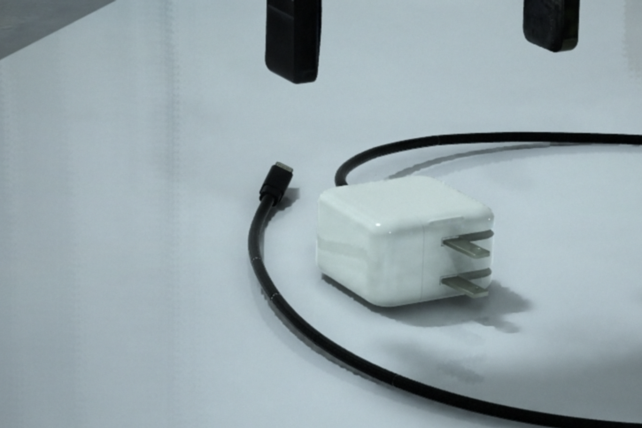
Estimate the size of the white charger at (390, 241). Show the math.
Real size ≈ 5.7 cm
Edge pixels: (316, 241), (493, 241)
Apparent size = 493 − 316 = 177 px
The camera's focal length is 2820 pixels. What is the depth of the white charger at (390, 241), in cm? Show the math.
Distance from the camera = focal length × real size / apparent size = 2820 × 5.7 / 177 = 90.8 cm
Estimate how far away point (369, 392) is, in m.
0.808
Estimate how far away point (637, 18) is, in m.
1.225
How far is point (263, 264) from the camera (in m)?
0.892
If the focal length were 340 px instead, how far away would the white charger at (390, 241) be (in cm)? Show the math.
Distance from the camera = focal length × real size / apparent size = 340 × 5.7 / 177 = 10.9 cm
